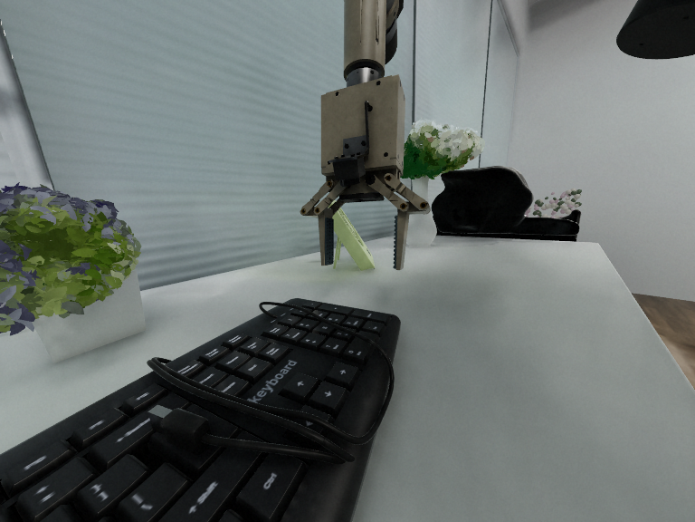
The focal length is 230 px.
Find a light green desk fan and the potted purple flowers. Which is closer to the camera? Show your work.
Light green desk fan: at (352, 243), depth ~ 44.6 cm
Potted purple flowers: at (71, 259), depth ~ 19.0 cm
Depths: 19.0 < 44.6
Closer to the camera: potted purple flowers
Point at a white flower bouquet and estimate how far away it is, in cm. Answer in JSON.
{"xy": [452, 155], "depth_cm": 57.0}
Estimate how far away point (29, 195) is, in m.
0.188
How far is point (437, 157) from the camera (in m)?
0.579
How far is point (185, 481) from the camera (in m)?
0.090
